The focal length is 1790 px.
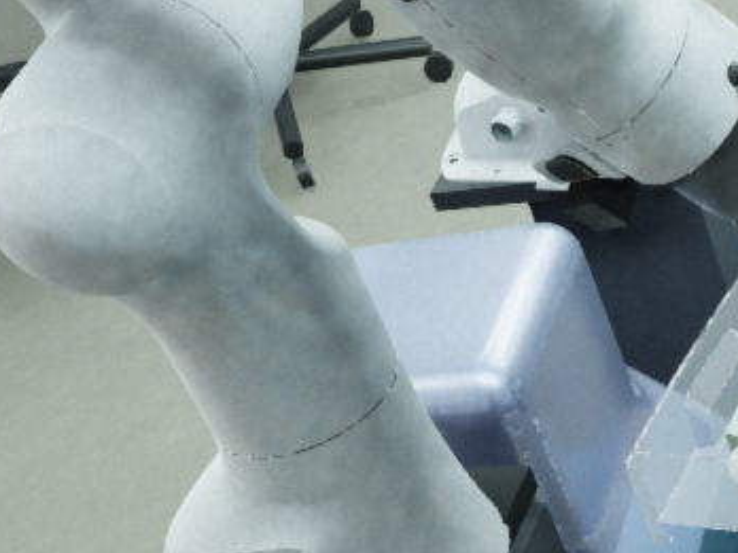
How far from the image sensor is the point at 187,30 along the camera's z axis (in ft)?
2.80

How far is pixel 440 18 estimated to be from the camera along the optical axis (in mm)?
777

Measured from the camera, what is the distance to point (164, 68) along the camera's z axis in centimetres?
82.6

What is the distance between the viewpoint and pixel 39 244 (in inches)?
31.70

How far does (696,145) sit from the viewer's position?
825 mm

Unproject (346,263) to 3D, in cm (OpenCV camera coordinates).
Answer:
(-1.1, -0.6, 94.0)

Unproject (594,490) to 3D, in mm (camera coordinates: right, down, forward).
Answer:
(160, 152, 1260)

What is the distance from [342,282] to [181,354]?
0.294 feet

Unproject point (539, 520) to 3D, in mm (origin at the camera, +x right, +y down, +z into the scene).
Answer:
(103, 147, 1072)

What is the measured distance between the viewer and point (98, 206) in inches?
31.15

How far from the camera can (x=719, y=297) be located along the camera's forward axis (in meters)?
1.40

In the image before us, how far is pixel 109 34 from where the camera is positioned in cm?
83.5

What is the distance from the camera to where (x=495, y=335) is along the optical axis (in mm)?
1196
